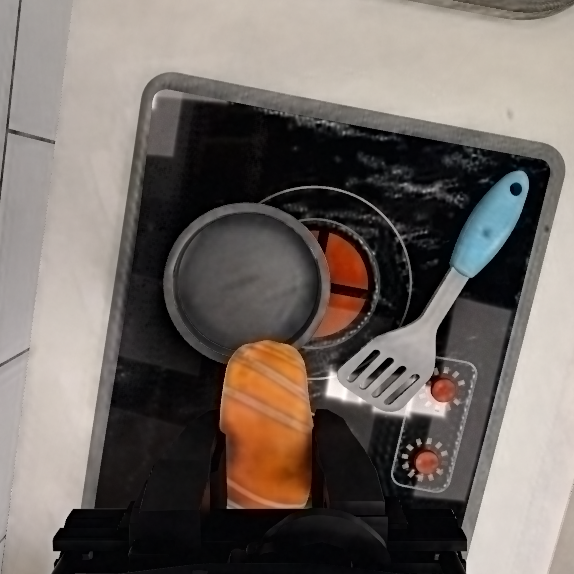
How far does the camera sit from the round container at (237,268)? Tell me briefly.
17.8 cm.
Depth estimate for pixel (490,51), please. Tell me briefly.
The depth is 18.8 cm.
How far do you reckon the round container at (237,268) is from the spatula at (500,202)? Tell me briefly.
I'd say 11.7 cm.
